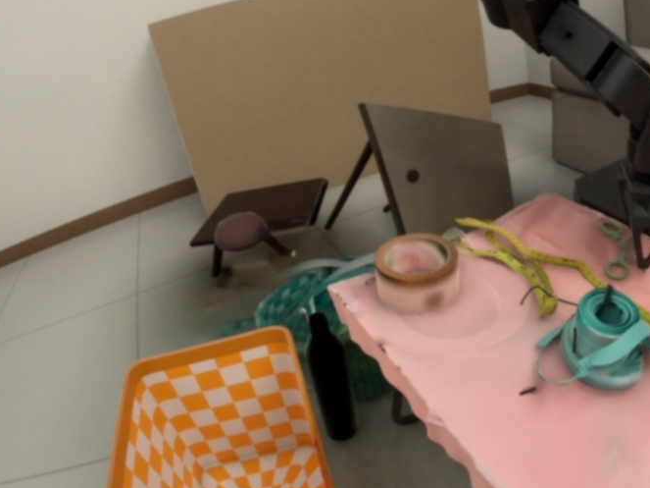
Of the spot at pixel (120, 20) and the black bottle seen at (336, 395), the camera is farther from the spot at pixel (120, 20).
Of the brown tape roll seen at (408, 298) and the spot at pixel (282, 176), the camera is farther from the spot at pixel (282, 176).
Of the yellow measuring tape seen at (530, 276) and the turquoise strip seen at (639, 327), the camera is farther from the yellow measuring tape.
